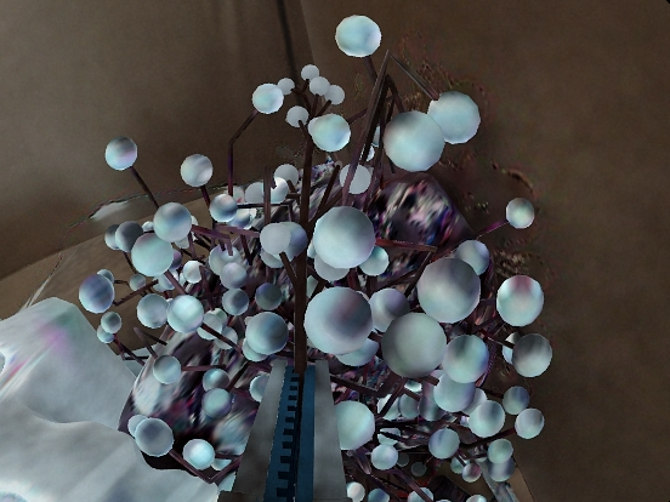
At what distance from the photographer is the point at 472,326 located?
0.245 feet

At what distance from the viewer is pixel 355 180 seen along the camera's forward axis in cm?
9.4

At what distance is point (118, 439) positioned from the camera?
8.6 cm

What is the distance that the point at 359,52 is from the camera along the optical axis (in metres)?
0.07

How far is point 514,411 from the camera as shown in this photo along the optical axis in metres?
0.10

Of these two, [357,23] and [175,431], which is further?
[175,431]

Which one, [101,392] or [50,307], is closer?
[50,307]

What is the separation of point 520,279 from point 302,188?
0.261 ft

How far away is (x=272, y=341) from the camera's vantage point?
0.250 feet

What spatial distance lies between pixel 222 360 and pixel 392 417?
0.260 ft

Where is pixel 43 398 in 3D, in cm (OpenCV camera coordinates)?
(-16.0, 8.3, 9.1)

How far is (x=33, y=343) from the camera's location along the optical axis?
0.10 m

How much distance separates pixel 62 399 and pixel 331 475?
181 mm

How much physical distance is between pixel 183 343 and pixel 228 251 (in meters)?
0.06

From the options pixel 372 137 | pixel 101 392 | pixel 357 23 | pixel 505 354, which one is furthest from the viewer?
pixel 101 392

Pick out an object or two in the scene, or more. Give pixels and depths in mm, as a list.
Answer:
- dark branch (297, 118): 136 mm

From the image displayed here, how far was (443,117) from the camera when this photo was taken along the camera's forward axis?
69 millimetres

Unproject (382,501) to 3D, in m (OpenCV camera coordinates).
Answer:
(0.024, 0.115, 0.101)
